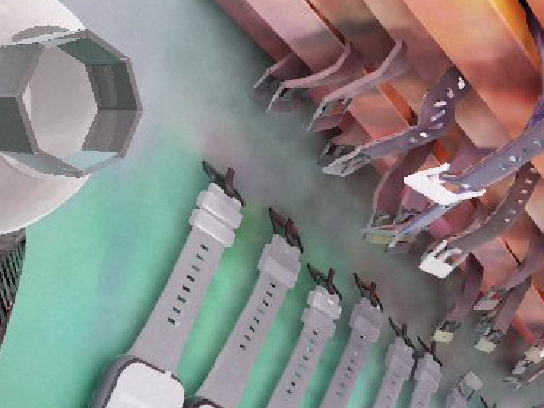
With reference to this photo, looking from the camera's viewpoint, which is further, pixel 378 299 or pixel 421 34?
pixel 378 299

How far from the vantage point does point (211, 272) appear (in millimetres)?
299

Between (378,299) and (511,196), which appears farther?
(378,299)

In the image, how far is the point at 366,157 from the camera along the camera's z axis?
0.272 m

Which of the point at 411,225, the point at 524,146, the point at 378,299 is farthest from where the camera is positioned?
the point at 378,299

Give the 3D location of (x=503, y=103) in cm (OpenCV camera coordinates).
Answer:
(7.8, -3.4, 24.5)

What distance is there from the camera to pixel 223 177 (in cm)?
31.2

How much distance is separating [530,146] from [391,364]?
21.8 cm

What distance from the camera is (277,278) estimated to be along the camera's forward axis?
329 mm

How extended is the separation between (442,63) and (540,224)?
0.127 meters

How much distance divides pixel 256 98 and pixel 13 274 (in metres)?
0.171

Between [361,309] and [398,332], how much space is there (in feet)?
0.146

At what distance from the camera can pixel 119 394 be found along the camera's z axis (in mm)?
261

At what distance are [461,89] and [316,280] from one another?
132mm

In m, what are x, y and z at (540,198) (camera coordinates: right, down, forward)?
(0.121, -0.003, 0.328)

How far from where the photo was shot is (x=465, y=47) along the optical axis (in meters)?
0.224

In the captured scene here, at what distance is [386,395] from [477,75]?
22.4 centimetres

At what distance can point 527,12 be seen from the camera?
216 millimetres

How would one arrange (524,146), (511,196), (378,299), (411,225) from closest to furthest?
(524,146)
(411,225)
(511,196)
(378,299)

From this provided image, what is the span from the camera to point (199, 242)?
0.961 ft

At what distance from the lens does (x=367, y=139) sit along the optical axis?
366 mm

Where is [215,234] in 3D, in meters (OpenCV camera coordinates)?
(-0.023, 0.013, 0.297)

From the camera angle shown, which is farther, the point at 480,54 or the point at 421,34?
the point at 421,34
